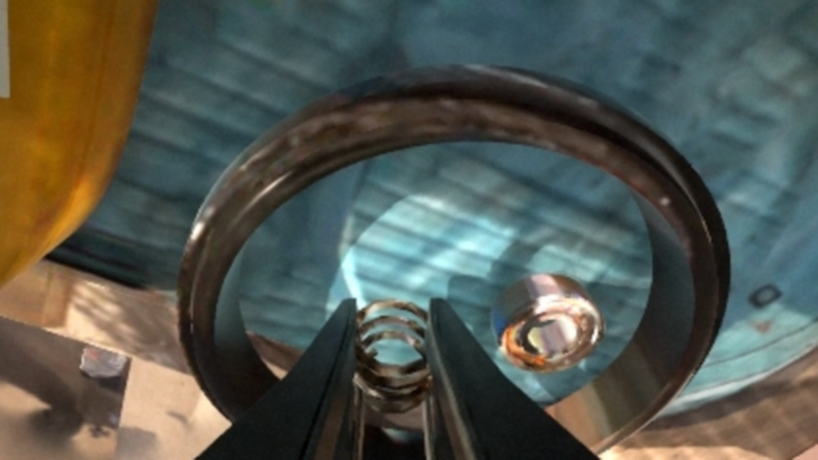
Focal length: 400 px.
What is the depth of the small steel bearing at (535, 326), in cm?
11.9
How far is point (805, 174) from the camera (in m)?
0.114
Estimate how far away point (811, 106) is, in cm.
10.6
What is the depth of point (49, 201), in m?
0.081
